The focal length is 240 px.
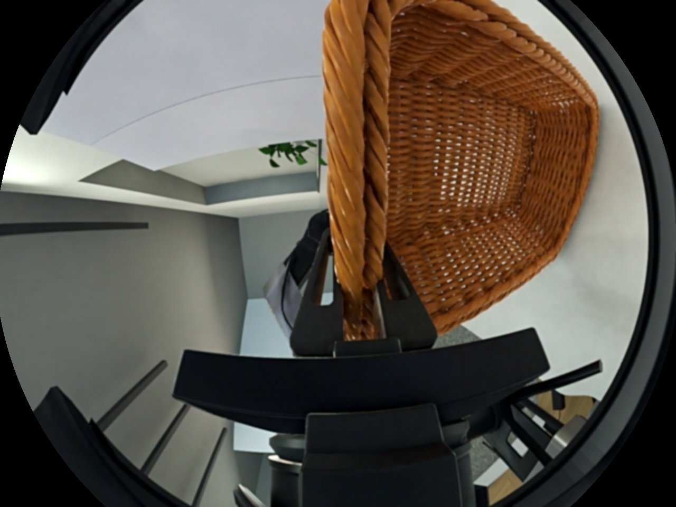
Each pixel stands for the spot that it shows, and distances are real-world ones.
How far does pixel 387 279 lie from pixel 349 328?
29 mm

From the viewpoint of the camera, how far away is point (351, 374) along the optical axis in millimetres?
50

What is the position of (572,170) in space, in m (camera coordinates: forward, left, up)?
(0.157, -0.257, 0.091)

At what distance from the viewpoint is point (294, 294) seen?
374 mm

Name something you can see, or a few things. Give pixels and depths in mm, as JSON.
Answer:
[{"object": "orange brown basket", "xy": [357, 66], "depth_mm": 44}]

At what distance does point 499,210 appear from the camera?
0.225 meters

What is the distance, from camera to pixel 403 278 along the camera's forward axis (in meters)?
0.089

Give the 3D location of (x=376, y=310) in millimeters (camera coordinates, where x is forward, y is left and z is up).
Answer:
(89, -15, -22)

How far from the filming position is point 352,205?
6.5 cm

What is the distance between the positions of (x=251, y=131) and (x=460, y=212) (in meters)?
0.769

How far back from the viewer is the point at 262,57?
0.358 metres

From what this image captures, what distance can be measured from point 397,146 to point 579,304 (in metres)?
0.284

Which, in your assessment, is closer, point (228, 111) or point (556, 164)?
point (556, 164)

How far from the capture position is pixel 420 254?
0.593 ft

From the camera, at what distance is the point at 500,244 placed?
195 mm

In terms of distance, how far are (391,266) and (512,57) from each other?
0.136 m

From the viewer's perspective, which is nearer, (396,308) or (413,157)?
(396,308)

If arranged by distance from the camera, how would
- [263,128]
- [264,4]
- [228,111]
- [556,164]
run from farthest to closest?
[263,128] > [228,111] > [264,4] > [556,164]
